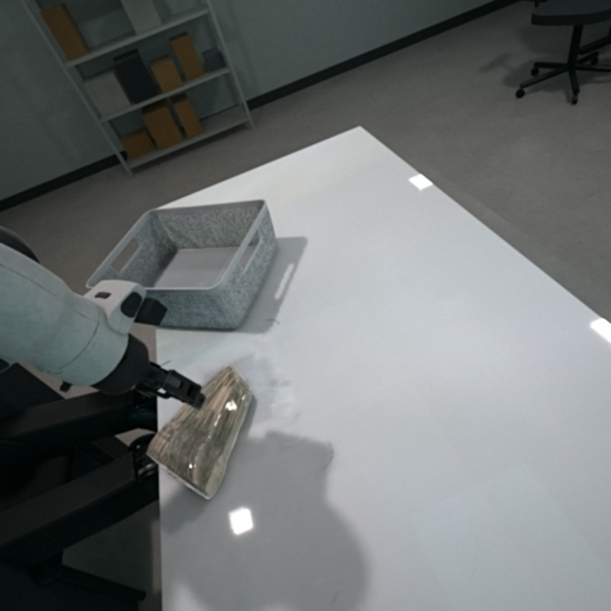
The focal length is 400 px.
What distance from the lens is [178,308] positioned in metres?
0.831

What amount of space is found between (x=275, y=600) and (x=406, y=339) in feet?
1.423

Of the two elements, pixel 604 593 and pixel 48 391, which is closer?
pixel 604 593

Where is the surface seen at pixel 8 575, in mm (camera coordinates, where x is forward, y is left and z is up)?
(864, 645, -586)

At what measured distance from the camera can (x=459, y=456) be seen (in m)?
0.553

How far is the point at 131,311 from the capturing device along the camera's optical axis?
46.3 cm

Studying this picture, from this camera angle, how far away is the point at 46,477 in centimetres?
108.8

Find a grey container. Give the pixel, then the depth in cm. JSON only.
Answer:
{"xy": [187, 290], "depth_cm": 76.5}

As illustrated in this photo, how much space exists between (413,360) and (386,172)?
641 millimetres

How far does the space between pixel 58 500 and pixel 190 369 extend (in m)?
0.463

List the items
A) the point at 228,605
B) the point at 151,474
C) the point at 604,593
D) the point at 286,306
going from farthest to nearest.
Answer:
the point at 151,474
the point at 286,306
the point at 228,605
the point at 604,593

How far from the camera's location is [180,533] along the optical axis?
0.581 metres

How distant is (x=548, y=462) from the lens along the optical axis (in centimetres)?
52.0

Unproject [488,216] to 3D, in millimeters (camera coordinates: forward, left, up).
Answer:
(2021, -932, 453)

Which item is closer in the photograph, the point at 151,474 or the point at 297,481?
the point at 297,481

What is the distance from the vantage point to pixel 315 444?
2.033 feet

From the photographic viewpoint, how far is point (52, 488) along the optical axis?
3.470ft

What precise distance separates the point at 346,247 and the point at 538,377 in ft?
1.592
